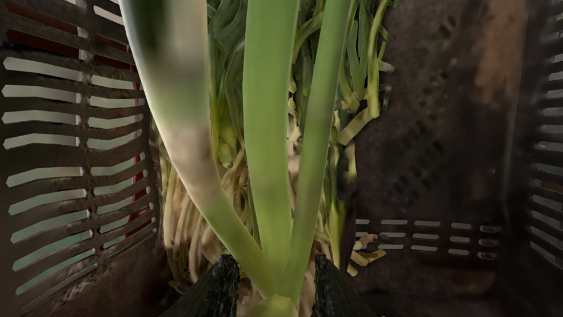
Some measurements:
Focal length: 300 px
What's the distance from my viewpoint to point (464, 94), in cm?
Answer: approx. 31.7 cm
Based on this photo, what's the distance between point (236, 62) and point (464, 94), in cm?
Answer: approx. 24.4 cm
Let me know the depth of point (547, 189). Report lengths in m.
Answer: approx. 0.271 m
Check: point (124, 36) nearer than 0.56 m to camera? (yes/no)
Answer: yes
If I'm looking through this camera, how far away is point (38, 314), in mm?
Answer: approx. 189 mm
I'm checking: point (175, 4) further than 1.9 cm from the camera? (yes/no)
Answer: yes
